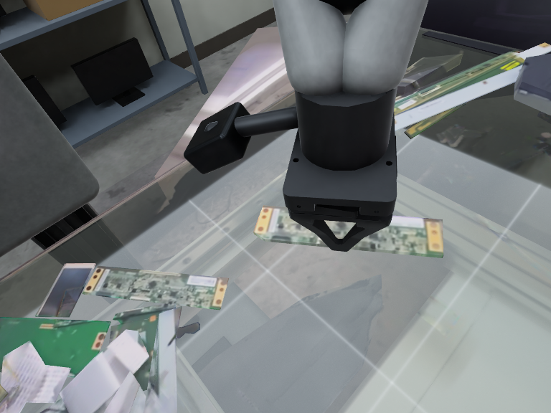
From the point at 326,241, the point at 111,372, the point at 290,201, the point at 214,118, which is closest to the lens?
the point at 290,201

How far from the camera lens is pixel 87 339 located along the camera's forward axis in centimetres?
31.8

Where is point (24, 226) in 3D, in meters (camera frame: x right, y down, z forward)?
(-0.306, 0.024, 0.402)

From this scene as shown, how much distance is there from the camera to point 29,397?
288 millimetres

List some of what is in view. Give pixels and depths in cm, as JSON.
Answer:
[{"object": "green board", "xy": [133, 288], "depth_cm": 34.9}]

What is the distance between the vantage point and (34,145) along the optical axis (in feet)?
1.200

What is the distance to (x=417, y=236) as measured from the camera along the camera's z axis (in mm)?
275

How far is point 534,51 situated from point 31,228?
0.792m

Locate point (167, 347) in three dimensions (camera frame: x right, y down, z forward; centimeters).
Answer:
(-9.9, 12.9, 30.1)

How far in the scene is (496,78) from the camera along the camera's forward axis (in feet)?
1.634

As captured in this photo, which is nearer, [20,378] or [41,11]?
[20,378]

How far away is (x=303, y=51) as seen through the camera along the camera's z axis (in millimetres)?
164

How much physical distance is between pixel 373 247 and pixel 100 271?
0.972ft

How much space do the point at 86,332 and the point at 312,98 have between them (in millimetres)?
311

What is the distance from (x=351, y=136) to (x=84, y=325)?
0.317 metres

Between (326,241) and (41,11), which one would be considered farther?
(41,11)

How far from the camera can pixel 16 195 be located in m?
0.379

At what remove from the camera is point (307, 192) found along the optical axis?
0.192m
